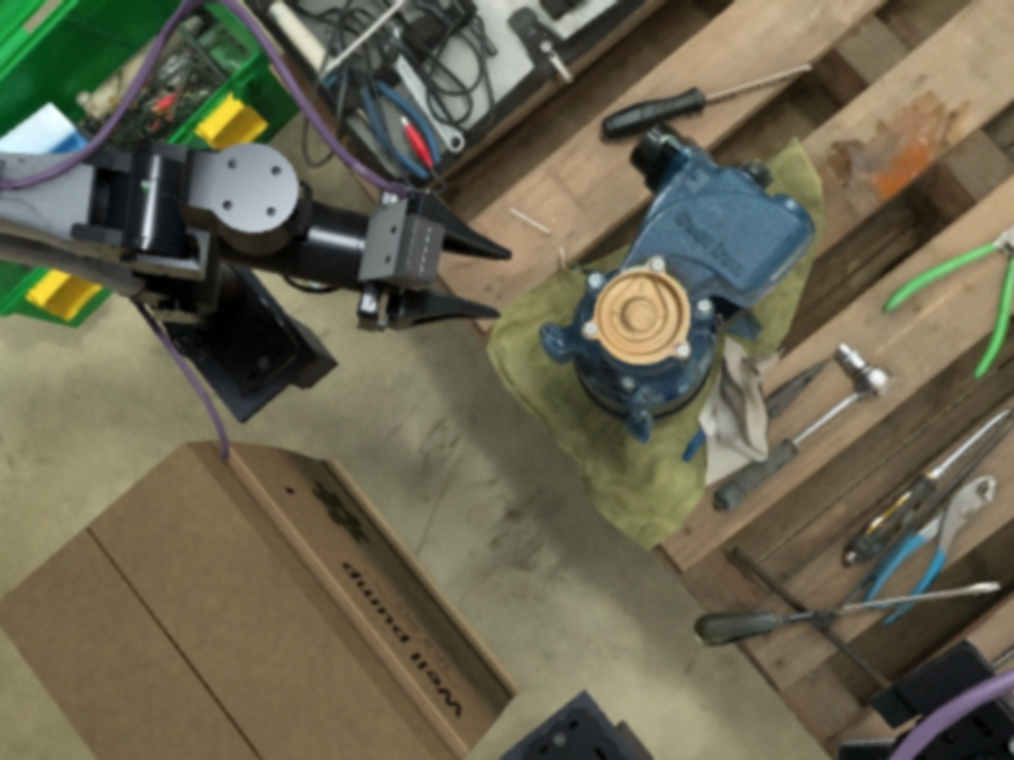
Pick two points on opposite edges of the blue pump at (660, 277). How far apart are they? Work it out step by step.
True size ≈ 22.1 cm
Edges: (581, 383), (750, 159)
Size in pixels = √((750 - 581)² + (383 - 159)²) = 281 px
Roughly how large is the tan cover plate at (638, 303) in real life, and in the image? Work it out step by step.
True size ≈ 7.4 cm
Edges: (625, 362), (670, 277)
Size in pixels = √((670 - 625)² + (362 - 277)²) = 96 px
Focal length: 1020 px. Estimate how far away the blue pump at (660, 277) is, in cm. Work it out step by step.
Depth = focal length · true size / size in pixels = 1020 · 22.1 / 281 = 80.2 cm
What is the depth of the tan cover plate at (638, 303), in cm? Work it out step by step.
Depth = focal length · true size / size in pixels = 1020 · 7.4 / 96 = 78.6 cm
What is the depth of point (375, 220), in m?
0.693
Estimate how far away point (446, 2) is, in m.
1.013
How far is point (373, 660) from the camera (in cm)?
89.8
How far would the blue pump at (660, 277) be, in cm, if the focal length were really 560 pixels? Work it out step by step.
Depth = focal length · true size / size in pixels = 560 · 22.1 / 281 = 44.0 cm
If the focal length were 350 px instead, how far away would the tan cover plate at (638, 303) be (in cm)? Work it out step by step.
Depth = focal length · true size / size in pixels = 350 · 7.4 / 96 = 27.0 cm
